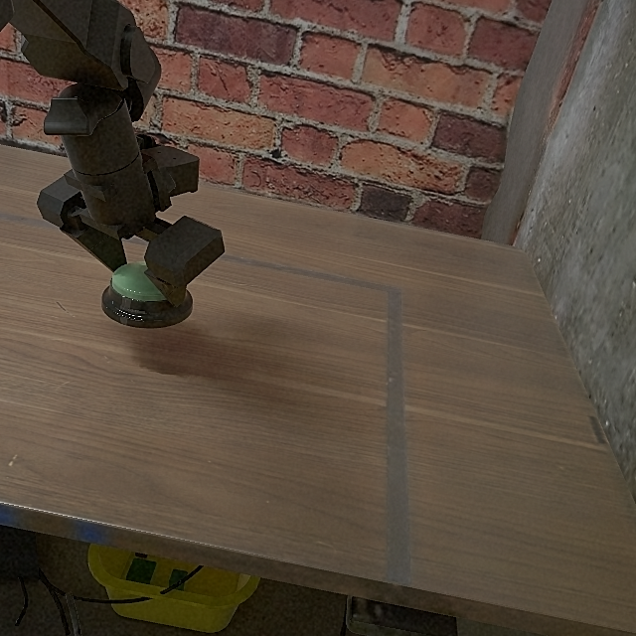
[request] At what distance from the camera does the spot at (495, 305) appear? Measure in millimetres.
[reply] About 927 mm
[request] At what distance from the camera does the spot at (57, 299) appear? Measure in millimetres.
[reply] About 752 mm
[request] At what distance from the camera does the spot at (328, 238) appear? Measure in millimetres.
[reply] About 1031 mm
